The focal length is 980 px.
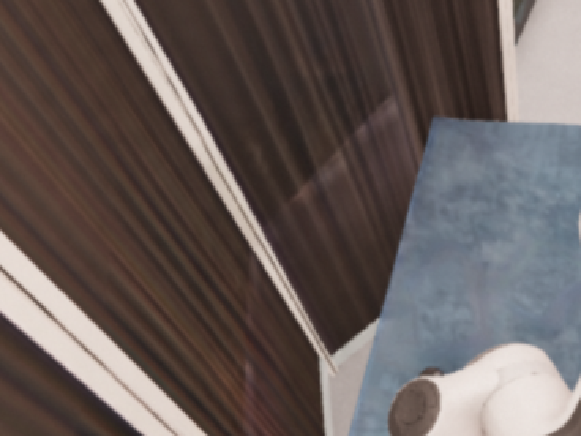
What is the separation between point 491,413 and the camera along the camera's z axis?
38.14 inches

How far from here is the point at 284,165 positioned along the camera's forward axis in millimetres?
1645

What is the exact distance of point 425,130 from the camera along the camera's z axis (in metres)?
1.820

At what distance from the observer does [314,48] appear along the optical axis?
1507 millimetres

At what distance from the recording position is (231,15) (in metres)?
1.367

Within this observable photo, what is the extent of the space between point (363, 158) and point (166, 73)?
0.517 meters

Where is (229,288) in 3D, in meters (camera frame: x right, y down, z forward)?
(-0.095, 0.110, 1.547)

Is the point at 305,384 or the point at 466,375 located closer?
the point at 466,375

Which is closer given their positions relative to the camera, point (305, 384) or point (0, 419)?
point (0, 419)

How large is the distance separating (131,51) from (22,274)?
0.484m

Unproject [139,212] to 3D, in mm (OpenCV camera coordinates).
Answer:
(-187, -7, 1222)

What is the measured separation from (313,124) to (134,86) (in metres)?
0.412

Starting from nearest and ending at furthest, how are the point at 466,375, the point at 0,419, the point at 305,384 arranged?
the point at 0,419
the point at 466,375
the point at 305,384

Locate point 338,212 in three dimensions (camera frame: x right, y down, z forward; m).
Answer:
(0.089, -0.010, 1.824)

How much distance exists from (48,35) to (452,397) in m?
0.564

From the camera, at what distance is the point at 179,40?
1.343 m

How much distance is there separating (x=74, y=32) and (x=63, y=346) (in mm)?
373

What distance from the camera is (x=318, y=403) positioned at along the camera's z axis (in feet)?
6.627

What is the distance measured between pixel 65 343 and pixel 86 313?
0.059m

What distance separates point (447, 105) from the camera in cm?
180.9

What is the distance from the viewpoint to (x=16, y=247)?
887 millimetres

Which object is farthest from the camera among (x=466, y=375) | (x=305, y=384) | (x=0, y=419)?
(x=305, y=384)
